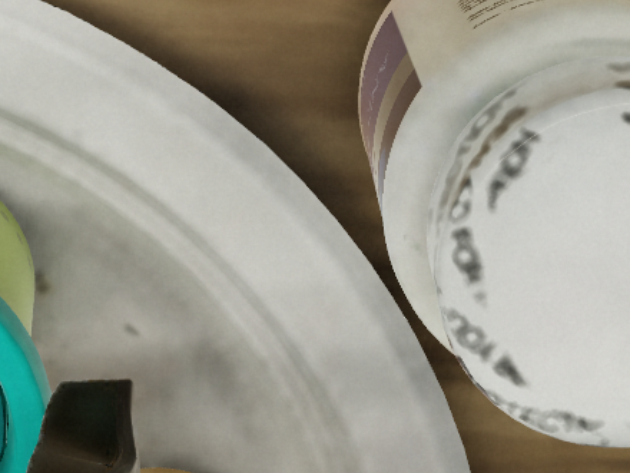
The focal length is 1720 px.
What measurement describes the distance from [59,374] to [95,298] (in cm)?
1.4

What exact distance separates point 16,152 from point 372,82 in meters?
0.051

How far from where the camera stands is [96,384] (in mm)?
151

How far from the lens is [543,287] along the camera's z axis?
0.175 meters

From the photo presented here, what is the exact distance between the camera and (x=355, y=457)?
25.0cm

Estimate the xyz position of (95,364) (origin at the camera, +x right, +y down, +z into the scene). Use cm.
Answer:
(-3.4, 2.0, 26.3)

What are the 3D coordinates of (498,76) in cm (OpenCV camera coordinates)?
(2.0, -1.7, 18.6)

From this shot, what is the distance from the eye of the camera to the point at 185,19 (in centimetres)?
24.9

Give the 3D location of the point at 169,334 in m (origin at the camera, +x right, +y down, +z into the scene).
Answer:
(-0.022, 0.015, 0.262)

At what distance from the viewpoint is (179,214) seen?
0.237 metres

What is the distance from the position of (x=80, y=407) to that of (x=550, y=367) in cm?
5.3

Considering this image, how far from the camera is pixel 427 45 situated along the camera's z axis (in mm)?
207

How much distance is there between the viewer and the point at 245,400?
26.4 cm

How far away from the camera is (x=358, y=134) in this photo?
255mm

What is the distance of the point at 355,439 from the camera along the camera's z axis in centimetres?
24.9
